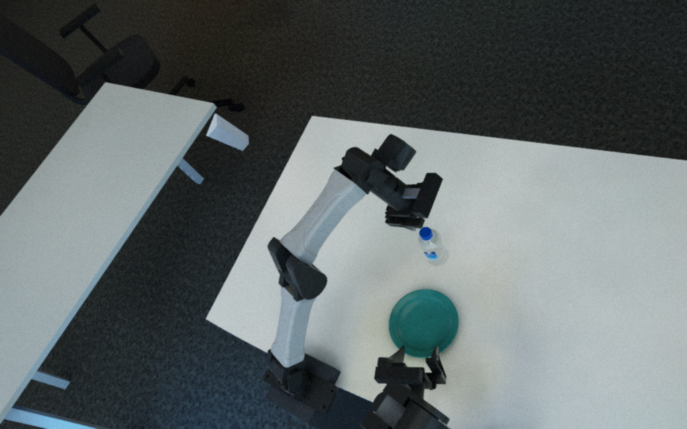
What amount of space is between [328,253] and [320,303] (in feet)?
0.500

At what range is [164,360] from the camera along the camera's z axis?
8.096ft

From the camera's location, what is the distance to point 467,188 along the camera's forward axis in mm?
1450

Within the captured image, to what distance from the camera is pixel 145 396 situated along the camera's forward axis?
240.4 centimetres

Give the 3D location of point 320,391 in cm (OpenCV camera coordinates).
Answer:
(-5.5, 42.4, 127.7)

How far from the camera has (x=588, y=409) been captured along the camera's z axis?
42.66 inches

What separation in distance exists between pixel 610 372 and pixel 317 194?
2.994 feet

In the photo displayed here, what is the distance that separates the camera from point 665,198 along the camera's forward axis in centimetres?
123.8

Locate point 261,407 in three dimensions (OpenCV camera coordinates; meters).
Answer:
(-0.330, 0.781, 2.167)

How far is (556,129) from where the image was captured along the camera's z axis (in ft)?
7.558

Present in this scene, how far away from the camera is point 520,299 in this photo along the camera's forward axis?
1246 mm

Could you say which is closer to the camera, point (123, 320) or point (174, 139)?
point (174, 139)

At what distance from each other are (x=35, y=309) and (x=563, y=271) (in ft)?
5.587

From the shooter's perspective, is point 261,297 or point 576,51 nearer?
point 261,297

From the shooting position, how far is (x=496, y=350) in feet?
3.963

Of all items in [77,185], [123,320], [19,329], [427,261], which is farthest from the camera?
[123,320]

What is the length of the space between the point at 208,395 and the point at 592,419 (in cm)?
166.1
